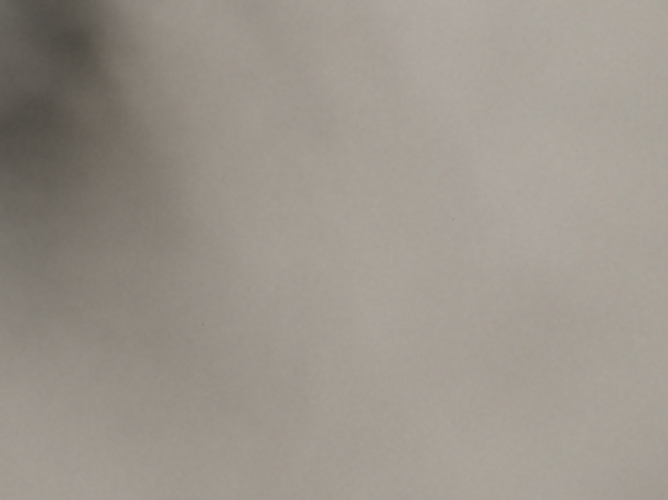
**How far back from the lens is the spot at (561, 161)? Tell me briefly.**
Depth: 1.41 meters.

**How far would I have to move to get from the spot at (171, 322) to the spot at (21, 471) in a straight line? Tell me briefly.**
Around 0.15 meters.

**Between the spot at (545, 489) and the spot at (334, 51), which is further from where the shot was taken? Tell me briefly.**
The spot at (334, 51).

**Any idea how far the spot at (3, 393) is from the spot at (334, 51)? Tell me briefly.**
Estimated: 0.40 meters.

